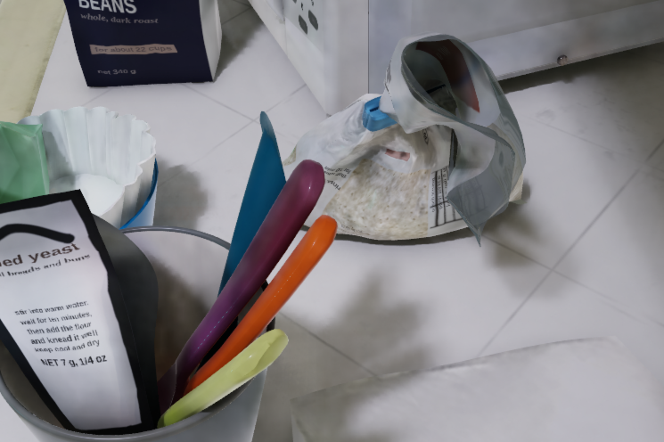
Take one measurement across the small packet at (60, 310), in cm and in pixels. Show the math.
Actual span ≈ 5.6 cm
Edge pixels: (7, 348), (143, 253)
Span in the image = √((143 − 7)² + (348 − 253)²) = 166 px
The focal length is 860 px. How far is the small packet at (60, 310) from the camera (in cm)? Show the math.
Depth = focal length × actual span / span in the image = 860 × 5.6 / 166 = 29.0 cm
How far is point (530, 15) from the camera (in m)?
0.529
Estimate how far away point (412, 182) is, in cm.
43.1
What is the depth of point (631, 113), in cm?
55.0
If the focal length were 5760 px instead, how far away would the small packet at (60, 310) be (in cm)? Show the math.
Depth = focal length × actual span / span in the image = 5760 × 5.6 / 166 = 194.3 cm
